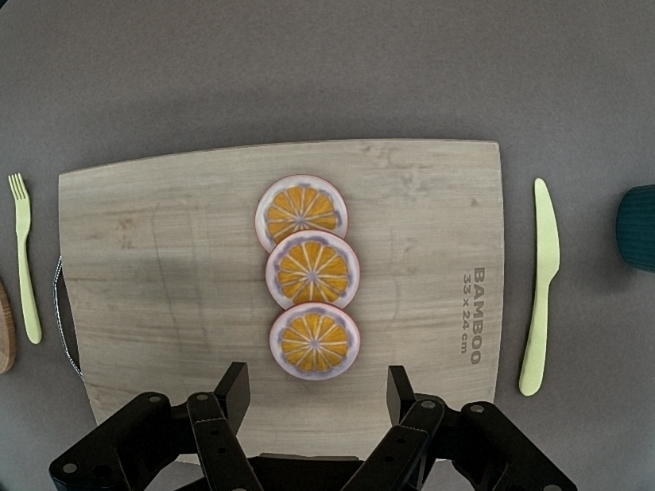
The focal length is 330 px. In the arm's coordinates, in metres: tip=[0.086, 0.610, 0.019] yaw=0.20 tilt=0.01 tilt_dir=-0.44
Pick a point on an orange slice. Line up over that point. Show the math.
Orange slice: at (300, 344)
Going straight down, the gripper lands at: (322, 351)
Offset right in the image ~ -0.013 m
Offset up in the image ~ 0.005 m
Image right, in the arm's axes = (cos(yaw), sin(yaw)) = (cos(0.20), sin(0.20)) = (0.980, 0.199)
Image up, in the arm's axes = (-sin(yaw), cos(yaw)) = (-0.199, 0.980)
Move = offset right * image right + offset up * image up = -0.013 * (0.980, 0.199) + 0.005 * (-0.199, 0.980) = (-0.014, 0.002) m
Target = tip + move = (0.086, 0.610) + (-0.014, 0.002) = (0.072, 0.612) m
Length of the move = sqrt((-0.014)**2 + 0.002**2) = 0.014 m
Lined up to begin with (within 0.02 m)? 0.014 < 0.02, so yes
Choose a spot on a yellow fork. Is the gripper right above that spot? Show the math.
Yellow fork: at (33, 322)
Going straight down, the gripper lands at: (322, 351)
Offset right in the image ~ -0.271 m
Offset up in the image ~ -0.013 m, after correcting for the viewing angle (in raw pixels, the point is above the landing spot)
Image right, in the arm's axes = (cos(yaw), sin(yaw)) = (cos(0.20), sin(0.20)) = (0.980, 0.199)
Image up, in the arm's axes = (-sin(yaw), cos(yaw)) = (-0.199, 0.980)
Move = offset right * image right + offset up * image up = -0.271 * (0.980, 0.199) + (-0.013) * (-0.199, 0.980) = (-0.263, -0.067) m
Target = tip + move = (0.086, 0.610) + (-0.263, -0.067) = (-0.177, 0.543) m
Length of the move = sqrt((-0.263)**2 + (-0.067)**2) = 0.271 m
Lined up (within 0.02 m)? 0.271 >= 0.02, so no
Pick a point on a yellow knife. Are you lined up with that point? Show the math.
Yellow knife: at (550, 245)
Going straight down, the gripper lands at: (322, 351)
Offset right in the image ~ 0.169 m
Offset up in the image ~ 0.065 m
Image right, in the arm's axes = (cos(yaw), sin(yaw)) = (cos(0.20), sin(0.20)) = (0.980, 0.199)
Image up, in the arm's axes = (-sin(yaw), cos(yaw)) = (-0.199, 0.980)
Move = offset right * image right + offset up * image up = 0.169 * (0.980, 0.199) + 0.065 * (-0.199, 0.980) = (0.153, 0.097) m
Target = tip + move = (0.086, 0.610) + (0.153, 0.097) = (0.239, 0.707) m
Length of the move = sqrt(0.153**2 + 0.097**2) = 0.181 m
Lined up (within 0.02 m)? 0.181 >= 0.02, so no
